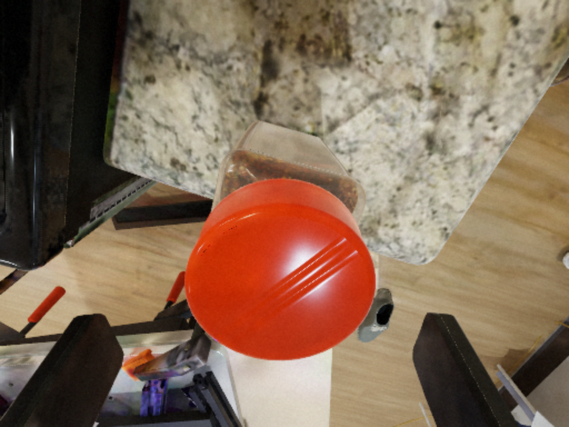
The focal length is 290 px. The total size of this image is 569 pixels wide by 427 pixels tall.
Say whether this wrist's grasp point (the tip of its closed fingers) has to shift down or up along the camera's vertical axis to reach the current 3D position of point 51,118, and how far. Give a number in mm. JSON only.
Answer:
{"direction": "up", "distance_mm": 77}

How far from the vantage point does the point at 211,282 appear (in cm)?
8.1

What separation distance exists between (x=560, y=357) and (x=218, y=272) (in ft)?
6.39

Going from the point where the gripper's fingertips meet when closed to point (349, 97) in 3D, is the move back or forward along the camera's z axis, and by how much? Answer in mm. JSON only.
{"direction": "forward", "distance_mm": 107}

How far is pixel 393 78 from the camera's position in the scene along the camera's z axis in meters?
0.20

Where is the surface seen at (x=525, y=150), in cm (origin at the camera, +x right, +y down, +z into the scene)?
(88.8, -23.2, 106.5)

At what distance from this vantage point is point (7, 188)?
0.16m

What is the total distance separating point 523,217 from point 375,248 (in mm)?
1285

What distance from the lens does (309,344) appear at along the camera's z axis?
3.56 inches

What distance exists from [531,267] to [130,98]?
5.356ft

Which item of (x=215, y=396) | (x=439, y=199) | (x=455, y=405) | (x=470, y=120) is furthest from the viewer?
(x=215, y=396)

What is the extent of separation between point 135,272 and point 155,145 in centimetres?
123.6

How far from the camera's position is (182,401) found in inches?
15.31

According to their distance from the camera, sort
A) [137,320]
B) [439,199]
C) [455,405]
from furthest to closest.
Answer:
[137,320] > [439,199] > [455,405]

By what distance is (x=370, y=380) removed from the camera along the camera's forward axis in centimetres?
154.9

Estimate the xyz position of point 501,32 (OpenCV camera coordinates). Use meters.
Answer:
(0.139, -0.116, 0.185)

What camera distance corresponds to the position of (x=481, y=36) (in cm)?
18.5

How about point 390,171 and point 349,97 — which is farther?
point 390,171

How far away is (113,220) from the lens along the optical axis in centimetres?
103.2

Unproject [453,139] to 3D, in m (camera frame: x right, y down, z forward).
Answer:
(0.124, -0.054, 0.211)

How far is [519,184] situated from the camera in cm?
111.6

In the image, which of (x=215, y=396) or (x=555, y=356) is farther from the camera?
(x=555, y=356)

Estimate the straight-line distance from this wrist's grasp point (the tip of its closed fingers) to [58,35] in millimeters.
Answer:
161

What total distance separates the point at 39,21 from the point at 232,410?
1.451 ft

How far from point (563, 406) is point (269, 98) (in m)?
1.91

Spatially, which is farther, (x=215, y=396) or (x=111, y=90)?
(x=215, y=396)

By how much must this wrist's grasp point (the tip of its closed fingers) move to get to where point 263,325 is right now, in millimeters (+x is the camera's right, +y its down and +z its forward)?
(-1, 7, -5)
